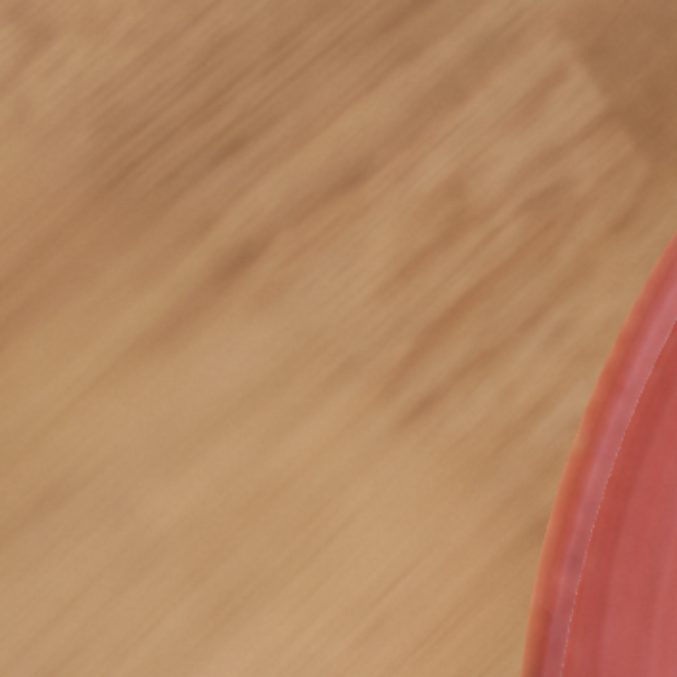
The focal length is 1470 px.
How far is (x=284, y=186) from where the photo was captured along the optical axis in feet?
0.975

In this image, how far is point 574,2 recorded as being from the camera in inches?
12.38

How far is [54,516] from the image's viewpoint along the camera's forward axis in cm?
29.0

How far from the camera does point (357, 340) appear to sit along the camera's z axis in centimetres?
30.7

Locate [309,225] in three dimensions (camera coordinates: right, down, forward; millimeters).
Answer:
(-6, -22, 300)

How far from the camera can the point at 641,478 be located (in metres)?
0.165

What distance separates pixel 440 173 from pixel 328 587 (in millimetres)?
91

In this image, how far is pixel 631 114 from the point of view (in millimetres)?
323

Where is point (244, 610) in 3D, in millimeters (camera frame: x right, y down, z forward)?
(-20, 57, 307)

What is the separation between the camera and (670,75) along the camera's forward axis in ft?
1.068

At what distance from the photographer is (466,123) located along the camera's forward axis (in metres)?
0.309

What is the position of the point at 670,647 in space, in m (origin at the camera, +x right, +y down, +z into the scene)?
(0.040, 0.037, 0.172)

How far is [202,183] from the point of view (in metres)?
0.291
